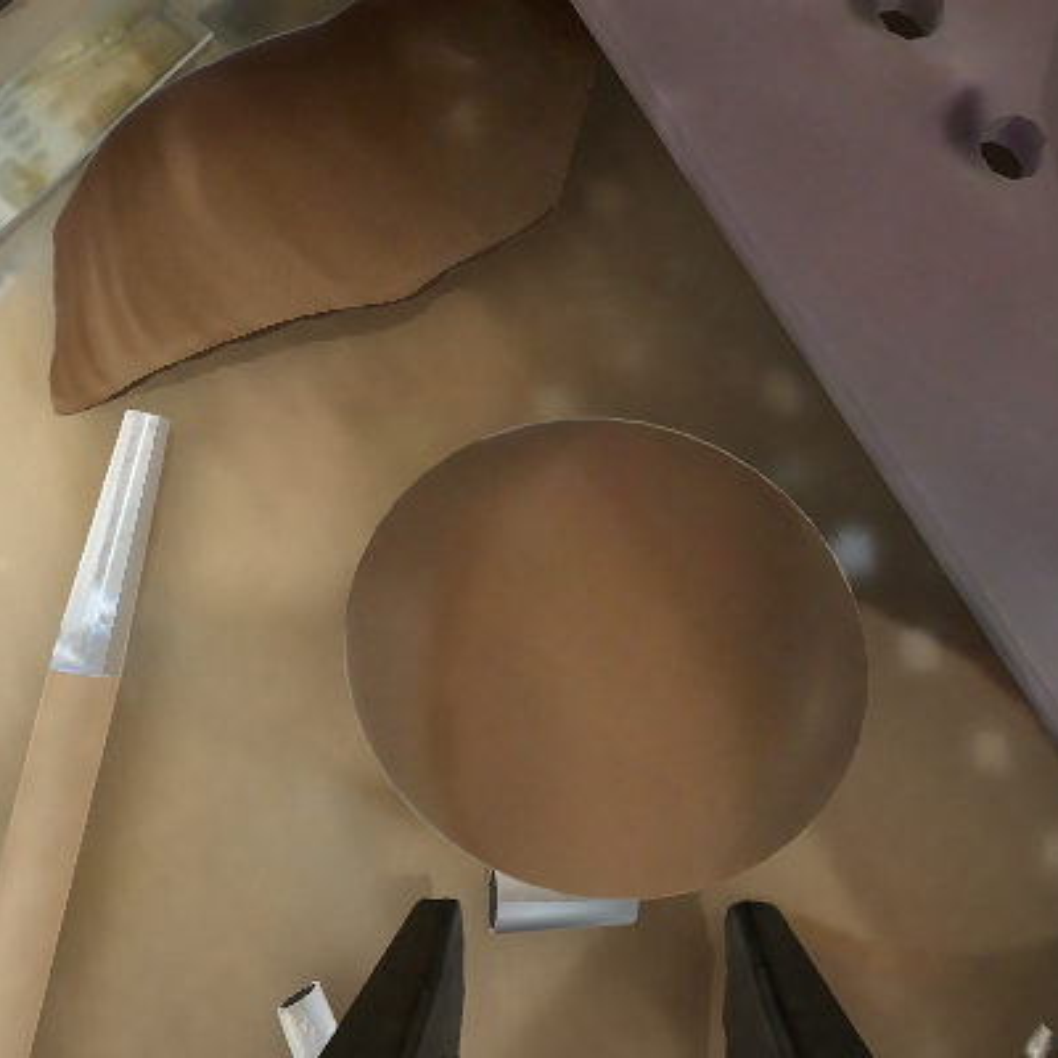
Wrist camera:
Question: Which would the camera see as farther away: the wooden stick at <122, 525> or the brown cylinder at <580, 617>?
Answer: The wooden stick sits farther back.

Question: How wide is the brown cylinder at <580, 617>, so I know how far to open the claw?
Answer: roughly 0.042 m

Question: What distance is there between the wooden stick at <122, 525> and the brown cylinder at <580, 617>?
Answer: I get 0.071 m.

